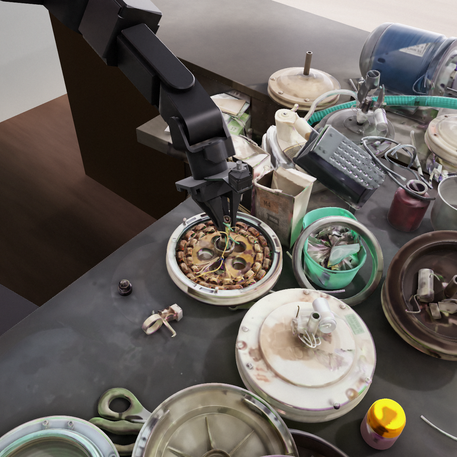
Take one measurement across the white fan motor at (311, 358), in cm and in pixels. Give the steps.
Physical size ≈ 20.0 cm
Edge pixels: (249, 308), (361, 399)
Size in the image = √((361 - 249)² + (399 - 308)²) = 144 px
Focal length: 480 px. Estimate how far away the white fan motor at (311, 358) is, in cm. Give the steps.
Depth = focal length × physical size / size in the image = 480 × 20.0 / 144 = 66.7 cm
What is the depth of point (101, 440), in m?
0.625
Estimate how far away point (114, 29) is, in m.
0.743
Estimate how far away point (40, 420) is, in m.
0.639
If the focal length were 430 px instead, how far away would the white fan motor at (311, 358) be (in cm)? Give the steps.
Depth = focal length × physical size / size in the image = 430 × 20.0 / 144 = 59.7 cm
